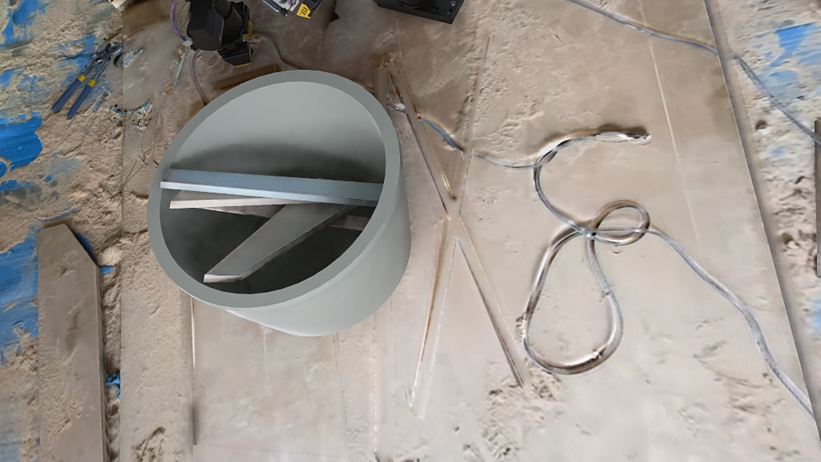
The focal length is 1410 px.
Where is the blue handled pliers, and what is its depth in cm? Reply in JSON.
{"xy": [104, 52], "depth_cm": 315.9}
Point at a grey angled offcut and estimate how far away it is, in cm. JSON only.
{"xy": [280, 228], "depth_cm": 249.6}
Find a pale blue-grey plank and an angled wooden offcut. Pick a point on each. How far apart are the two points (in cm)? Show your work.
Pale blue-grey plank: pixel (359, 197), depth ~ 256.2 cm
Angled wooden offcut: pixel (74, 415), depth ~ 269.8 cm
Offset across the image ~ 68.7 cm
Depth offset = 269.8 - 256.2 = 13.6 cm
Straight-line distance = sqrt(offset across the image**2 + depth offset**2) = sqrt(68.7**2 + 13.6**2) = 70.0 cm
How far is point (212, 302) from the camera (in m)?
2.348
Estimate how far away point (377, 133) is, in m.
2.498
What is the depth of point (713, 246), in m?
2.464
